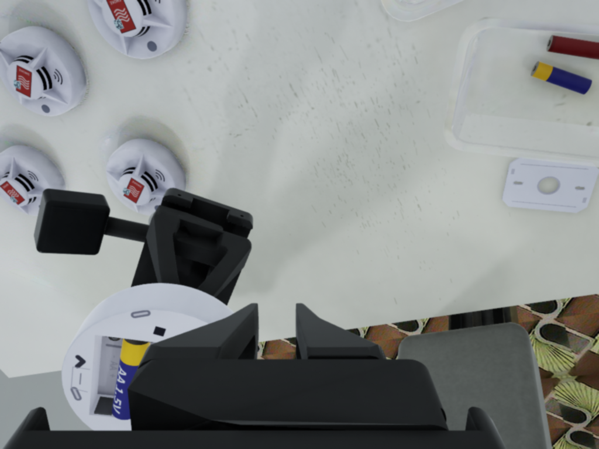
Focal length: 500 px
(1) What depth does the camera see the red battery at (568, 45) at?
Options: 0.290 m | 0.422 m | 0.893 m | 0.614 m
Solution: 0.422 m
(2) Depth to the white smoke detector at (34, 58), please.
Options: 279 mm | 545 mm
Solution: 545 mm
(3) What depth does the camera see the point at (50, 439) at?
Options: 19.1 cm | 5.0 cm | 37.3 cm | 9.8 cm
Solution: 9.8 cm
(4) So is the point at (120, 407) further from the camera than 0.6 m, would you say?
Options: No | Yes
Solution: No
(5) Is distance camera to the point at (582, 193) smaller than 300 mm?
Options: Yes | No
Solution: No
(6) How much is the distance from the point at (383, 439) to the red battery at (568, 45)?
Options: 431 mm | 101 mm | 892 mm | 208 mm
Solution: 431 mm
